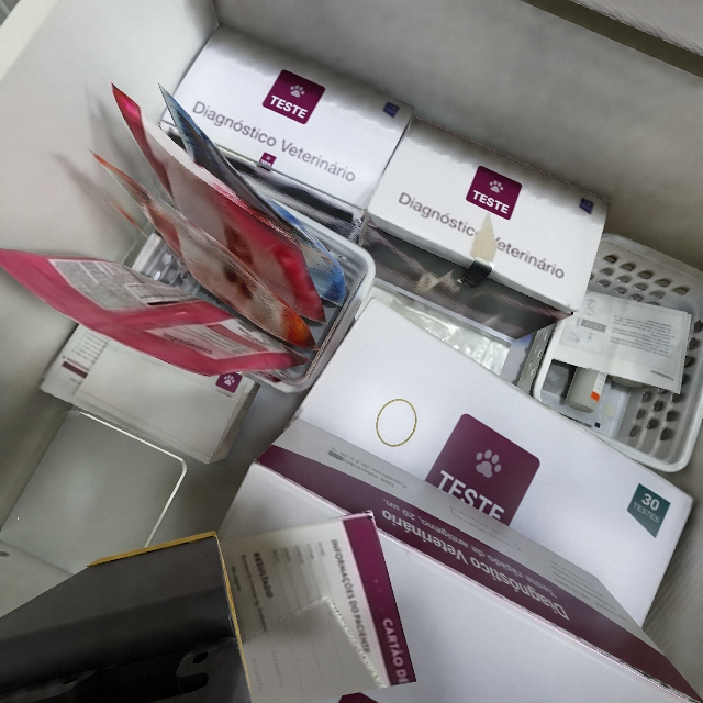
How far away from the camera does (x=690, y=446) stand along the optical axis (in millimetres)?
296

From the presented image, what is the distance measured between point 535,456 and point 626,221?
205mm

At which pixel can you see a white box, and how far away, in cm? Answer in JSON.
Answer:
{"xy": [450, 246], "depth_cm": 27.6}

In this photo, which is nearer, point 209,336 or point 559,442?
point 209,336

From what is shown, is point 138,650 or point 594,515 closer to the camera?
point 138,650

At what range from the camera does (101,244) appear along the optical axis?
293 mm

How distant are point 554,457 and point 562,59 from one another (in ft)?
0.81

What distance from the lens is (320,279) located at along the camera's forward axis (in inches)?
12.00

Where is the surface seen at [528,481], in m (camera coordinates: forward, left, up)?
(0.273, -0.121, -0.089)

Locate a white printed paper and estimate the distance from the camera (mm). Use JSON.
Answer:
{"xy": [629, 337], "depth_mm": 341}

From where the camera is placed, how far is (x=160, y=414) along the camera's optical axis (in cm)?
29.2

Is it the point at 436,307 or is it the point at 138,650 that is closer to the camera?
the point at 138,650

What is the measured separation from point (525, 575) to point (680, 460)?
18.9cm

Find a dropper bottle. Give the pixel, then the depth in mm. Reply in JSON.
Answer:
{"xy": [587, 391], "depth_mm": 334}

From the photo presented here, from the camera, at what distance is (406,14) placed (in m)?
0.24

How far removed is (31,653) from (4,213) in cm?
22.9

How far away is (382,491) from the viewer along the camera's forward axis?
8.10 inches

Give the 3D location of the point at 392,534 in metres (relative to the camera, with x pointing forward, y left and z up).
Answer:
(0.170, -0.017, -0.077)

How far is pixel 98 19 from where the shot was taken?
0.718 ft

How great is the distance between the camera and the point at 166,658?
0.07 metres
